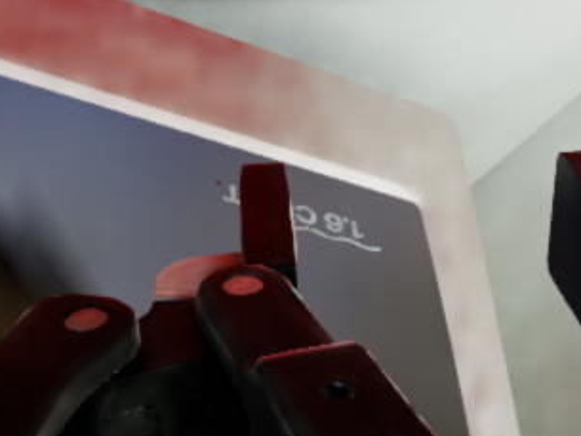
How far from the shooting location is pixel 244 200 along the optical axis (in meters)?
0.154

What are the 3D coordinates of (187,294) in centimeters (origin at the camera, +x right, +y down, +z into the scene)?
(-1.3, 1.0, 13.4)

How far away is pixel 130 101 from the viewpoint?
0.904 feet

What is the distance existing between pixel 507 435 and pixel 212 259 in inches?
6.05

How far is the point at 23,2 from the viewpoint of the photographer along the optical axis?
277 mm

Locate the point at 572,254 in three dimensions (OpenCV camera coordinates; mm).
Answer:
(42, 6, 163)

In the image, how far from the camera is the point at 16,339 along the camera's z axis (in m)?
0.115

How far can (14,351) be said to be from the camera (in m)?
0.113

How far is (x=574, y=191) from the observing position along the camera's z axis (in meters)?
0.161

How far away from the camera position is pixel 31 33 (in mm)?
272

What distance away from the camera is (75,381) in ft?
0.357

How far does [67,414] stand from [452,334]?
7.51 inches

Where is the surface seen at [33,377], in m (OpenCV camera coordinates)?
(-0.027, 0.017, 0.108)

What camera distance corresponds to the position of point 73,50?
27.6cm
